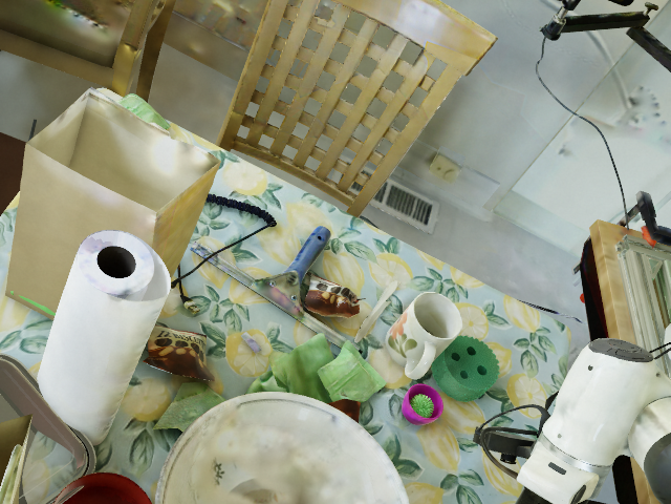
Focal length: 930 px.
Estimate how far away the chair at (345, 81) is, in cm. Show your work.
True size ~ 36.4 cm
Endpoints: (255, 35), (427, 123)
Size in the image = sqrt((427 - 255)**2 + (123 - 35)**2) = 193 px
Depth = focal length * true size / size in the image = 930 * 36.4 / 193 = 175.4 cm
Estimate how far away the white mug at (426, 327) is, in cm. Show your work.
True size ~ 12.5 cm
Endpoints: (396, 363), (450, 300)
Size in the image = sqrt((450 - 396)**2 + (363 - 300)**2) = 83 px
Depth = focal length * true size / size in the image = 930 * 12.5 / 83 = 140.1 cm
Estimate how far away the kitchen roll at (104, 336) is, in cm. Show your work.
True size ~ 10.4 cm
Endpoints: (55, 315), (141, 352)
Size in the image = sqrt((141 - 55)**2 + (352 - 315)**2) = 94 px
Depth = focal length * true size / size in the image = 930 * 10.4 / 94 = 102.9 cm
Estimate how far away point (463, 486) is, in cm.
133.3
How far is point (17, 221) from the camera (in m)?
1.112
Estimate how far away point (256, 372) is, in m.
1.308
